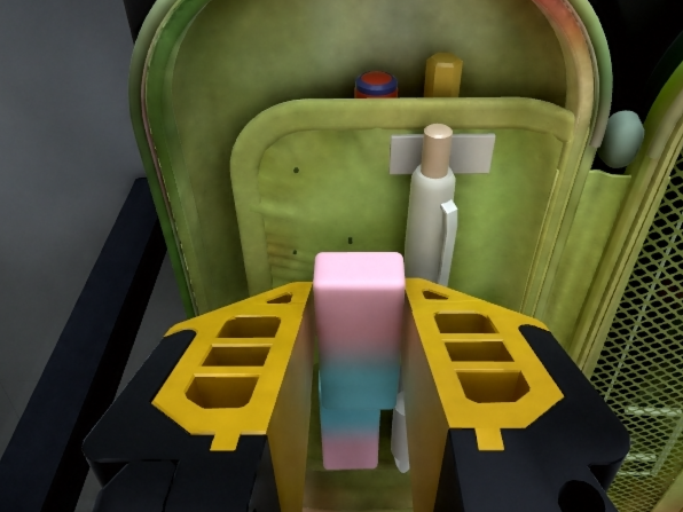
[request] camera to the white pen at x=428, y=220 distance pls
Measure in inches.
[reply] Approximately 5.6 in.
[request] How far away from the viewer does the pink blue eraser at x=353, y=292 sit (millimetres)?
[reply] Close to 126 mm.
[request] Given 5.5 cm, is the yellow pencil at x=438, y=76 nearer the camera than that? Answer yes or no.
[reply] No
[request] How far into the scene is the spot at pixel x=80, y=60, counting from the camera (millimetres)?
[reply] Maybe 591 mm.
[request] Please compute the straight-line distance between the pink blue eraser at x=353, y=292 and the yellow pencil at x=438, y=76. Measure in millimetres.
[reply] The distance is about 53 mm.
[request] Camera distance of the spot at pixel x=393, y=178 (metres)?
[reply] I'd say 0.147 m.
